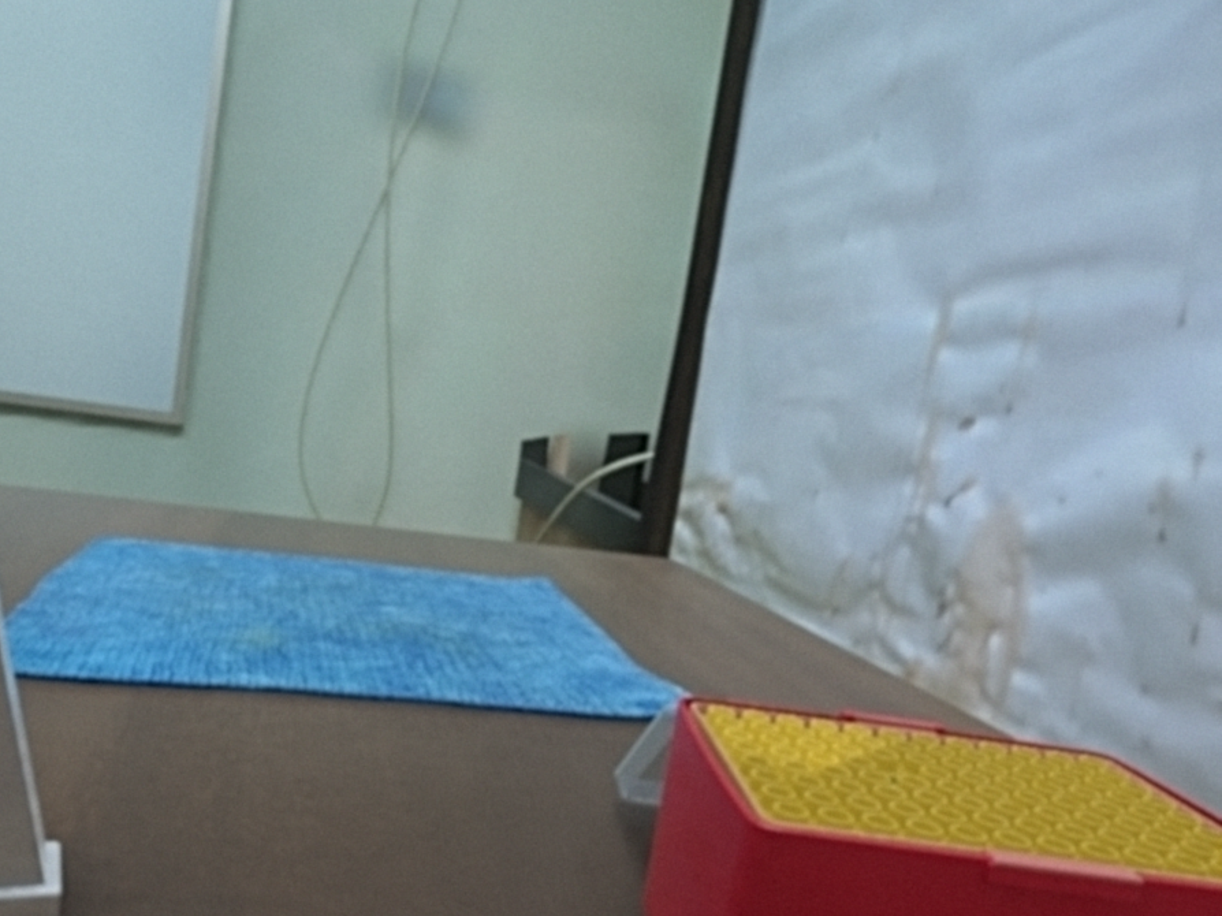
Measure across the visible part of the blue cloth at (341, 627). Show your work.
Real span ≈ 30.6 cm
Edges: (19, 604), (619, 647)
Span in pixels = √((619 - 19)² + (647 - 604)²) = 602 px
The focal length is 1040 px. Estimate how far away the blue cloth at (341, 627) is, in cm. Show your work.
Distance from the camera = focal length × real span / span in pixels = 1040 × 30.6 / 602 = 52.9 cm
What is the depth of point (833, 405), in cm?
75.9
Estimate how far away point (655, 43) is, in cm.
178.4
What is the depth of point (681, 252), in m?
1.834
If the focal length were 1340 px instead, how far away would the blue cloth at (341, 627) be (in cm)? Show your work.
Distance from the camera = focal length × real span / span in pixels = 1340 × 30.6 / 602 = 68.1 cm
